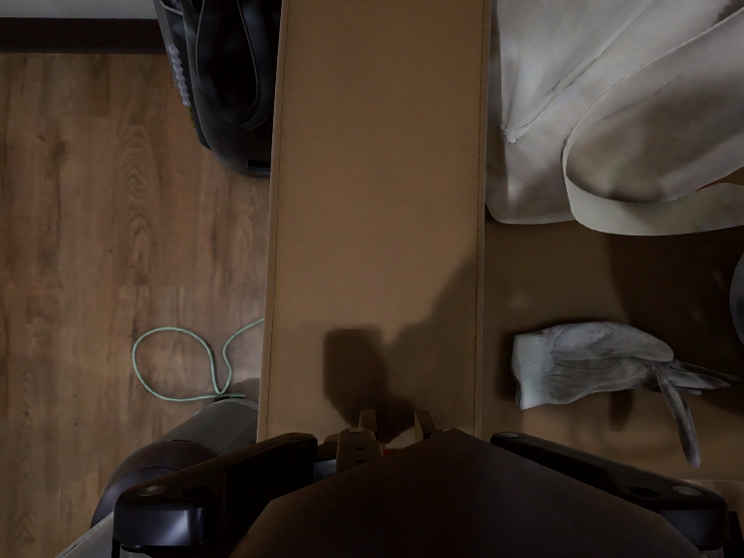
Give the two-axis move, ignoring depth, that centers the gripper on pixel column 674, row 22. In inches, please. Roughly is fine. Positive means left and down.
[-6, -8]
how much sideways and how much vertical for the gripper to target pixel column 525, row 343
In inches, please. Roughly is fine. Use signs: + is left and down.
[-5, -1]
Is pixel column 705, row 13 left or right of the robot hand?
right
